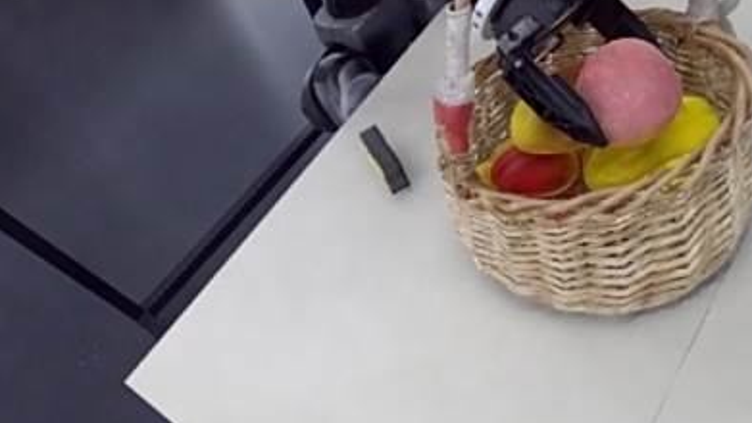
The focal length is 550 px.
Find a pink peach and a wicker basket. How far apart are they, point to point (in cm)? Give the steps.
Pink peach: pixel (649, 95), depth ≈ 31.0 cm
Wicker basket: pixel (693, 245), depth ≈ 33.3 cm
Difference across the image ≈ 9.1 cm
Depth difference = 33.3 - 31.0 = 2.3 cm
Total distance = sqrt(difference across the image^2 + depth difference^2) = sqrt(9.1^2 + 2.3^2) = 9.4 cm
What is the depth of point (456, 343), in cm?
40.8
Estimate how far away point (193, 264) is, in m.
1.605
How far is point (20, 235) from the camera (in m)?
1.231
